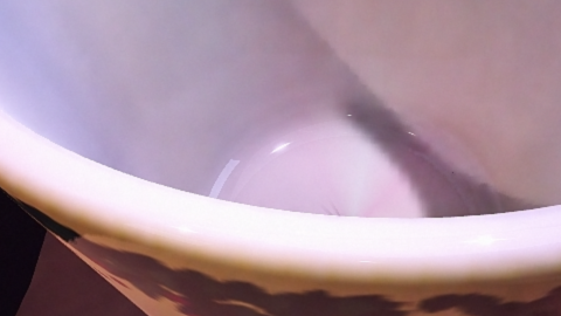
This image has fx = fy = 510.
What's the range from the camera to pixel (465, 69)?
From the lens, pixel (465, 69) is about 9.7 cm away.
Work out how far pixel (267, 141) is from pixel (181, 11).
Pixel (181, 11) lies at a distance from pixel (267, 141) of about 4.0 cm.
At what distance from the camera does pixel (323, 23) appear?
From where the picture was taken, pixel (323, 23) is about 10.2 cm away.
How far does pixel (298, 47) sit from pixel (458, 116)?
The Euclidean distance from pixel (458, 116) to pixel (298, 47) measures 3.7 cm.
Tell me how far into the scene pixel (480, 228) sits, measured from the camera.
Pixel (480, 228) lies at roughly 2.2 cm from the camera.
